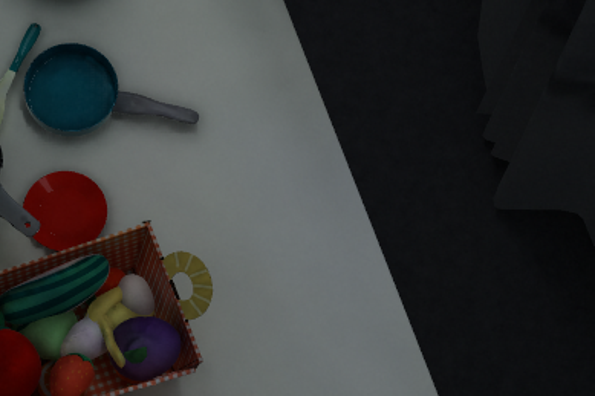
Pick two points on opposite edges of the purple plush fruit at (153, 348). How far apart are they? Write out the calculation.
True span ≈ 6.8 cm
Edge pixels: (119, 348), (180, 348)
Span in the image = 180 − 119 = 61 px
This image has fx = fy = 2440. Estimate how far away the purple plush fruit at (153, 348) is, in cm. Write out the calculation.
Depth = focal length × true span / span in the image = 2440 × 6.8 / 61 = 272.0 cm
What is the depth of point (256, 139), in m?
2.92
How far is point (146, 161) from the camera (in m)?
2.91
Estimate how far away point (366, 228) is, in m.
2.88
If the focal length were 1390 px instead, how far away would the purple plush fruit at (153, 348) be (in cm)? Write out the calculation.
Depth = focal length × true span / span in the image = 1390 × 6.8 / 61 = 155.0 cm
